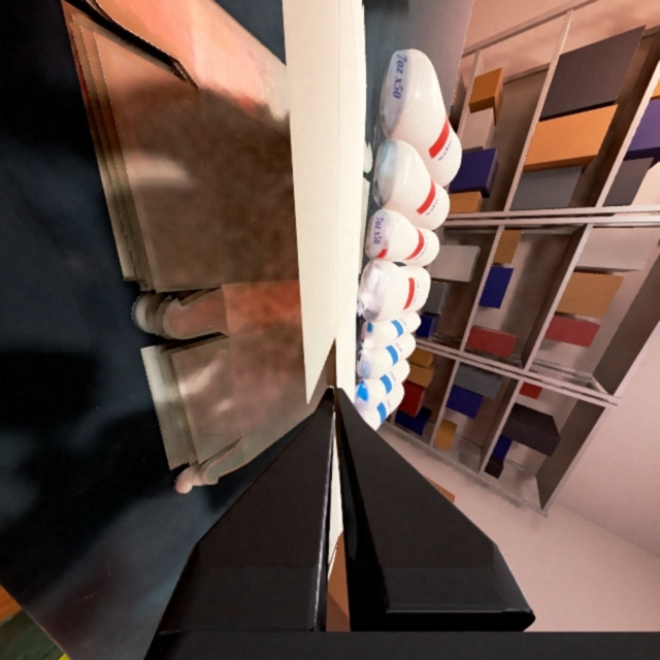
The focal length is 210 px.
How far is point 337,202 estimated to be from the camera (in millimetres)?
87

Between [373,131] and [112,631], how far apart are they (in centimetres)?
69.1

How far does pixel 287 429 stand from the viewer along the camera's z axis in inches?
13.12

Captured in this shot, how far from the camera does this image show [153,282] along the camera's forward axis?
0.519 feet

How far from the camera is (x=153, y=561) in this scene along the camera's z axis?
0.232 meters

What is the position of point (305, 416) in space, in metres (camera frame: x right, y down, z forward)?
(-0.042, 0.150, 0.364)

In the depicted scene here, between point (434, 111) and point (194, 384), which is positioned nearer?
point (194, 384)

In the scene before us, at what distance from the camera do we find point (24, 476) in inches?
5.60

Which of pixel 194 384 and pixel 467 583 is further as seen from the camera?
pixel 194 384

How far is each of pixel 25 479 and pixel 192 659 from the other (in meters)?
0.237

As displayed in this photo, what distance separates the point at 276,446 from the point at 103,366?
26.2 centimetres

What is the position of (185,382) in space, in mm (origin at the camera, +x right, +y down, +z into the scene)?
(-134, 48, 193)

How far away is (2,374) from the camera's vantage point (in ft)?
0.409

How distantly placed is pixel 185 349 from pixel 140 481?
13.7 centimetres

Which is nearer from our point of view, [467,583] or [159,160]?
[467,583]

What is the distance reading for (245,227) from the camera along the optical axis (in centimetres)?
19.8

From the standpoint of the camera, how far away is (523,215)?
1.374 meters
